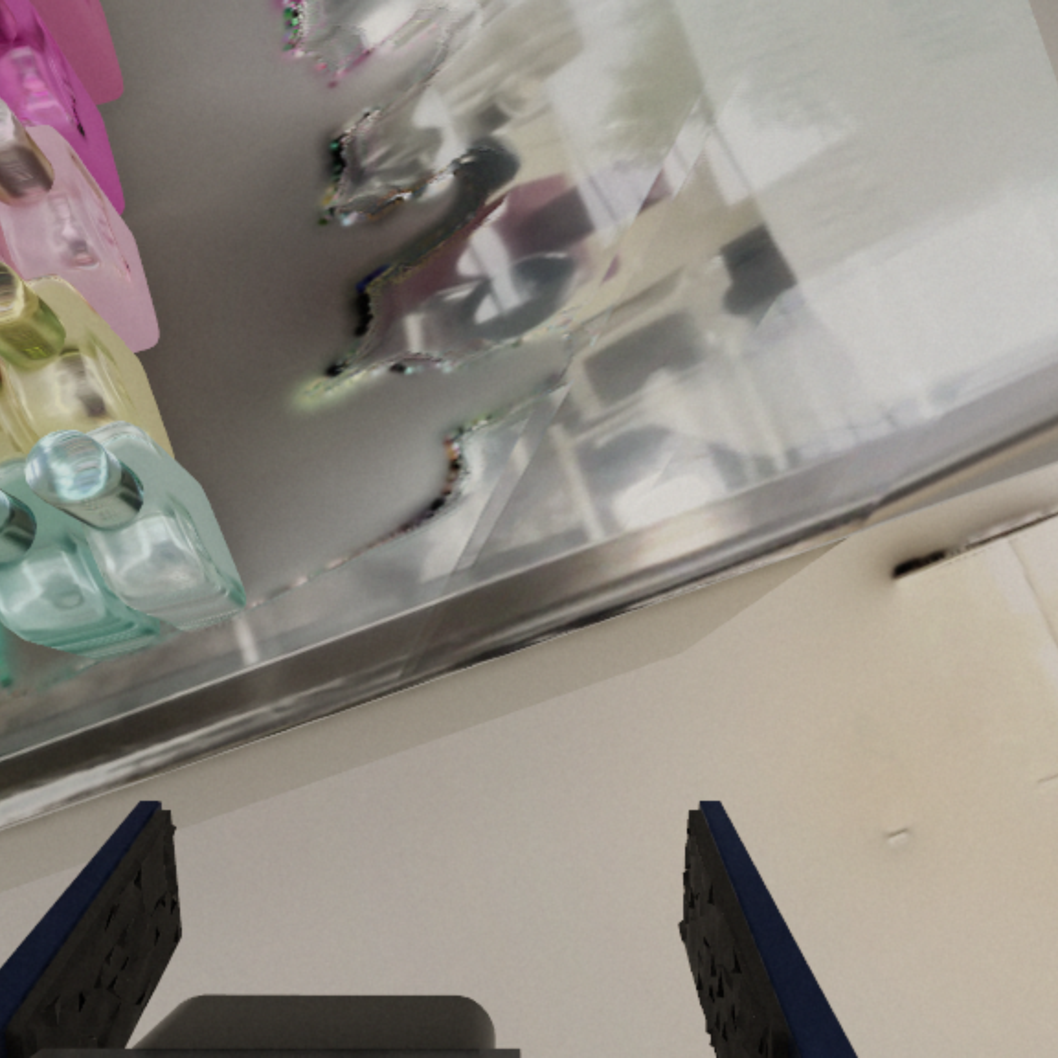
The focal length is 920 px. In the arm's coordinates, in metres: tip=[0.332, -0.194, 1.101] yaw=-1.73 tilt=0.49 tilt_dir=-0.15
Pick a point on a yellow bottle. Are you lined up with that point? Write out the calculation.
Yellow bottle: pixel (100, 382)
Spot straight below the gripper: (497, 786)
Error right in the picture ≈ -0.121 m
Error up in the picture ≈ 0.141 m
Picture right, in the arm's axes = (cos(yaw), sin(yaw)) = (cos(-1.73), sin(-1.73)) = (-0.159, -0.987)
Picture up, in the arm's axes = (-sin(yaw), cos(yaw)) = (0.987, -0.159)
Move = error right · picture right + error up · picture up = -0.121 · (-0.159, -0.987) + 0.141 · (0.987, -0.159) = (0.158, 0.097) m
Goal = tip + move = (0.332, -0.194) + (0.158, 0.097) = (0.490, -0.097) m
Distance to move = √(0.158² + 0.097²) = 0.185 m
Lined up (within 0.02 m)? 0.185 ≥ 0.02, so no
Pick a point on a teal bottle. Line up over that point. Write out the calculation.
Teal bottle: pixel (182, 579)
Spot straight below the gripper: (497, 786)
Error right in the picture ≈ -0.089 m
Error up in the picture ≈ 0.076 m
Picture right, in the arm's axes = (cos(yaw), sin(yaw)) = (cos(-1.73), sin(-1.73)) = (-0.159, -0.987)
Picture up, in the arm's axes = (-sin(yaw), cos(yaw)) = (0.987, -0.159)
Move = error right · picture right + error up · picture up = -0.089 · (-0.159, -0.987) + 0.076 · (0.987, -0.159) = (0.089, 0.076) m
Goal = tip + move = (0.332, -0.194) + (0.089, 0.076) = (0.421, -0.118) m
Distance to move = √(0.089² + 0.076²) = 0.117 m
Lined up already (within 0.02 m)? 0.117 ≥ 0.02, so no
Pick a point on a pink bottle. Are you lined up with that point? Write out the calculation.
Pink bottle: pixel (54, 225)
Spot straight below the gripper: (497, 786)
Error right in the picture ≈ -0.140 m
Error up in the picture ≈ 0.195 m
Picture right, in the arm's axes = (cos(yaw), sin(yaw)) = (cos(-1.73), sin(-1.73)) = (-0.159, -0.987)
Picture up, in the arm's axes = (-sin(yaw), cos(yaw)) = (0.987, -0.159)
Move = error right · picture right + error up · picture up = -0.140 · (-0.159, -0.987) + 0.195 · (0.987, -0.159) = (0.215, 0.107) m
Goal = tip + move = (0.332, -0.194) + (0.215, 0.107) = (0.547, -0.087) m
Distance to move = √(0.215² + 0.107²) = 0.240 m
Lined up (within 0.02 m)? 0.240 ≥ 0.02, so no
